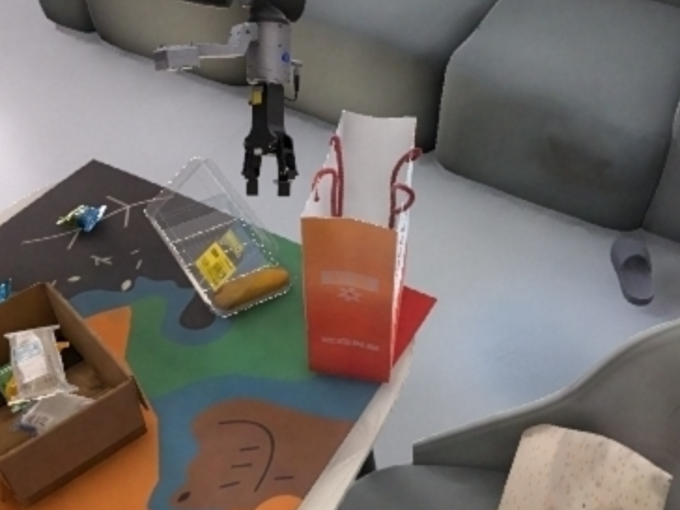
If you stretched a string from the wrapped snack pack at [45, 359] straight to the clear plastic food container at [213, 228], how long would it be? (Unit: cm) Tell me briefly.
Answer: It comes to 26.2cm.
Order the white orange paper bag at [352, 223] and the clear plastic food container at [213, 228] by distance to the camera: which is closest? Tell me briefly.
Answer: The white orange paper bag is closer.
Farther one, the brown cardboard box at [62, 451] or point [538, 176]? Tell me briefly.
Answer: Point [538, 176] is deeper.
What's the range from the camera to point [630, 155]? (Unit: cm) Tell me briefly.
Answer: Approximately 202.3cm.
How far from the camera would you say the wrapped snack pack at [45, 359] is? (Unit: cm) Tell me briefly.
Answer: That's 92.7cm.
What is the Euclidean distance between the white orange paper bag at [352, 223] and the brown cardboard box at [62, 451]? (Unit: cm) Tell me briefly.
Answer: Best guess: 37.5cm.
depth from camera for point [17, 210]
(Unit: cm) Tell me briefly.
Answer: Somewhere near 123.3cm.
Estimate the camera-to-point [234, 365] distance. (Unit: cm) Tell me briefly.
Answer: That's 102.5cm.
